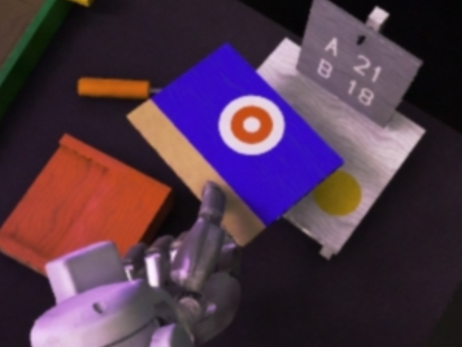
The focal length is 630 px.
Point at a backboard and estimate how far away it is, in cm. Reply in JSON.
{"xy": [248, 127], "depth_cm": 59.7}
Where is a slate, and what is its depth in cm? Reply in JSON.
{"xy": [355, 78], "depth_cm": 63.1}
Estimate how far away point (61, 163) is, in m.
0.654
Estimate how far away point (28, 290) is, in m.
0.640
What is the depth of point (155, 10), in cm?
77.6
